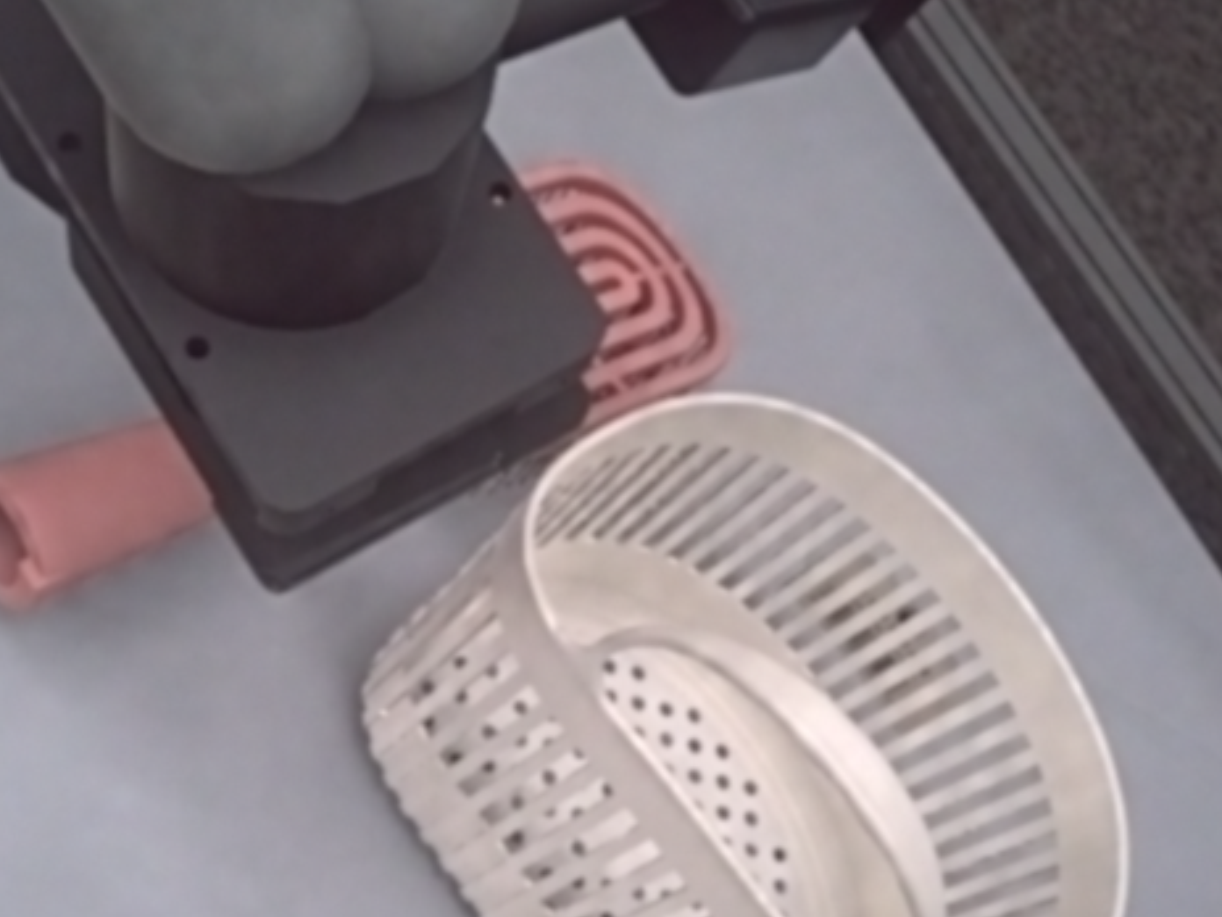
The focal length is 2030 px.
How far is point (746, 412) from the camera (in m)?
0.45
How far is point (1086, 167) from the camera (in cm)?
182.0
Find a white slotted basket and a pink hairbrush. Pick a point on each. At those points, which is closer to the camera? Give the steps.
White slotted basket: at (738, 673), depth ≈ 35.9 cm
Pink hairbrush: at (85, 525), depth ≈ 43.8 cm
Comparison: 35.9 < 43.8
Closer: white slotted basket
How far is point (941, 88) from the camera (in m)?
1.72
